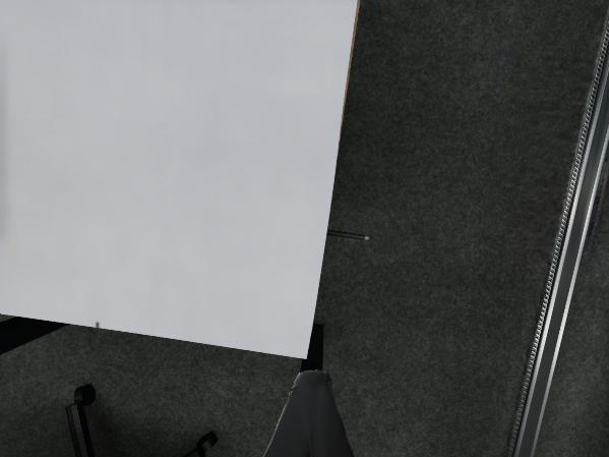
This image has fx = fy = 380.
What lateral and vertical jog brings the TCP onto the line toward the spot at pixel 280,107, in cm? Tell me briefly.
Move the gripper 4 cm left and 1 cm up.
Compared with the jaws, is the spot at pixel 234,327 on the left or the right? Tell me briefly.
The answer is left.
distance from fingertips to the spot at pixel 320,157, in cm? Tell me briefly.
30 cm from the fingertips.
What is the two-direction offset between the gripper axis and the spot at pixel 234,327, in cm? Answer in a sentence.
It's 9 cm left and 19 cm down in the gripper's frame.
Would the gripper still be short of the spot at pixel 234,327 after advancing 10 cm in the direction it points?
Yep
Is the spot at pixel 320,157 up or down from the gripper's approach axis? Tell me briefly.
It's down in the gripper's frame.
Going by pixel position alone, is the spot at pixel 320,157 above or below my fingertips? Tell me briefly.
The spot at pixel 320,157 appears above the fingertips in the shot.
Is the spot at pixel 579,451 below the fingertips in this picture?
Yep.
